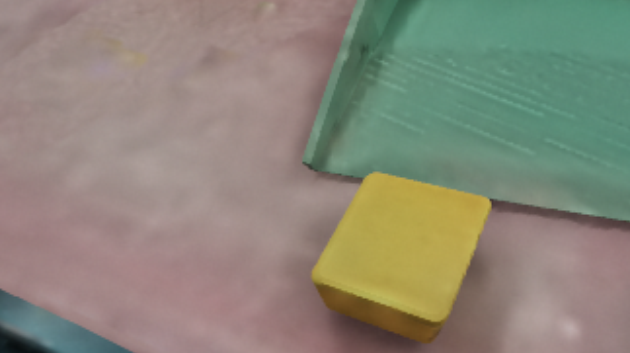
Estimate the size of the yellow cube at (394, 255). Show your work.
Physical size ≈ 4.2 cm
Edge pixels: (368, 323), (423, 183)
Size in the image = √((423 - 368)² + (323 - 183)²) = 150 px
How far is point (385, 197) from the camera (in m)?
0.131
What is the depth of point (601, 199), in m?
0.158
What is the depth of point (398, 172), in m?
0.168
